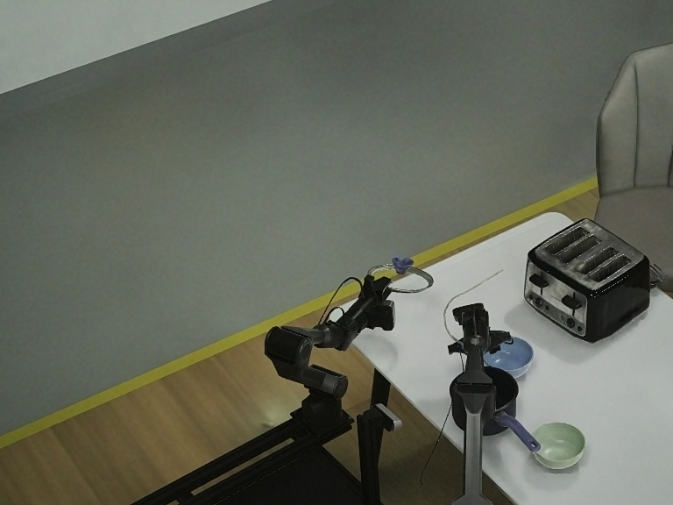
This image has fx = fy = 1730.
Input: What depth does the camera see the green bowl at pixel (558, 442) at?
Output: 4.13 m
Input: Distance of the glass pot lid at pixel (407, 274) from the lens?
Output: 4.34 m
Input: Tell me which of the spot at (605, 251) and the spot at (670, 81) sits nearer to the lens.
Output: the spot at (605, 251)
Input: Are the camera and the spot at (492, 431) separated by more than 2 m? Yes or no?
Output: yes
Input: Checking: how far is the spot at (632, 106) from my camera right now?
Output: 5.24 m
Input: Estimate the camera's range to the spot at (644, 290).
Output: 4.44 m
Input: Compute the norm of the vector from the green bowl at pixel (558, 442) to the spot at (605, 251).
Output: 0.58 m
